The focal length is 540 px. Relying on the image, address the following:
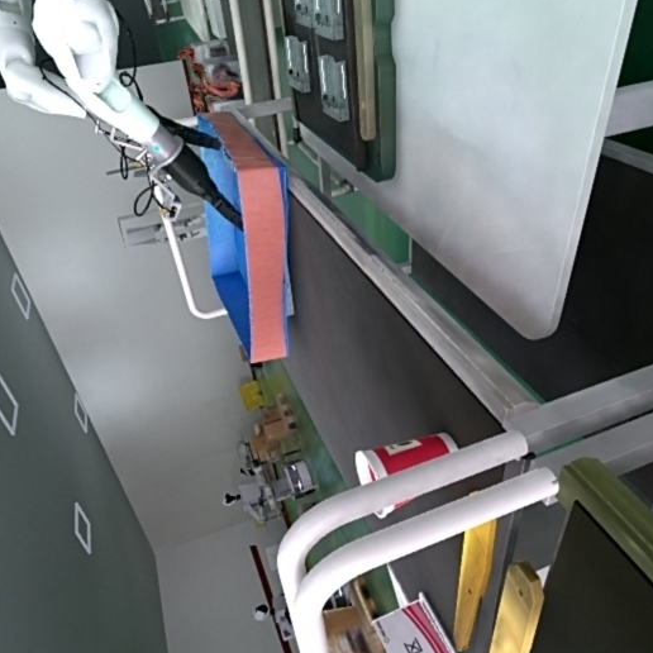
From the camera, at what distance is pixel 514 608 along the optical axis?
605 millimetres

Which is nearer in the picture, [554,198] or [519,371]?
[554,198]

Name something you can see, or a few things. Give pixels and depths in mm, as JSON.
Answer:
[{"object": "silver metal accessory", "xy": [303, 82], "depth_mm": 1383}]

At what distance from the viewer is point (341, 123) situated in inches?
48.75

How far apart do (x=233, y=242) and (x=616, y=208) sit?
1036mm

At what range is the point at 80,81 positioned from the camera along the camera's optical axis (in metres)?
0.86

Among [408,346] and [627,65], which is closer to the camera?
[408,346]

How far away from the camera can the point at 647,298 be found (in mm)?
1173

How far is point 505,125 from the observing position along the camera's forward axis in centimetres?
78.4

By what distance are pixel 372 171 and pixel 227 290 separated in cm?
65.2

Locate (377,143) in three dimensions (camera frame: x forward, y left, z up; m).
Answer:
(1.118, -0.106, 0.376)

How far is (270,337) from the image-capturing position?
4.397ft

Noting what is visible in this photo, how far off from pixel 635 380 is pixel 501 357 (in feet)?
4.00

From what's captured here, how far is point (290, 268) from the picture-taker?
1.32 m

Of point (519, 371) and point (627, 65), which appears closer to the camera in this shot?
point (627, 65)

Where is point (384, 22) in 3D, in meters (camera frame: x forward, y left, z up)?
(0.995, -0.105, 0.554)

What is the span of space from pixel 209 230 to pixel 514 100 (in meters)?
1.08

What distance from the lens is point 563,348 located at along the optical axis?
1477 mm
